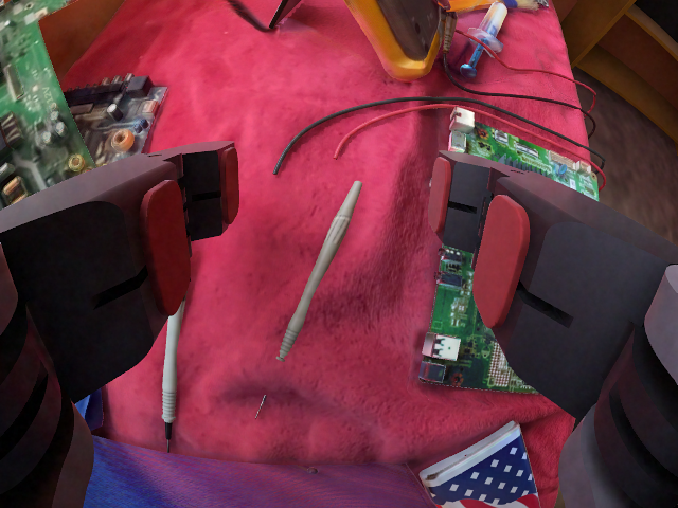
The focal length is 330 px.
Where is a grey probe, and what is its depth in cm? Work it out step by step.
Location: (329, 246)
Endpoints: (281, 361), (359, 180)
Apparent size = sqrt((359 - 281)**2 + (361 - 180)**2) = 197 px
True size ~ 11.8 cm
Depth = focal length * true size / apparent size = 330 * 11.8 / 197 = 19.8 cm
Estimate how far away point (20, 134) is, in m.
0.141
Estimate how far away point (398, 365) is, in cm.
17.8
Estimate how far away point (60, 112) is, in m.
0.162
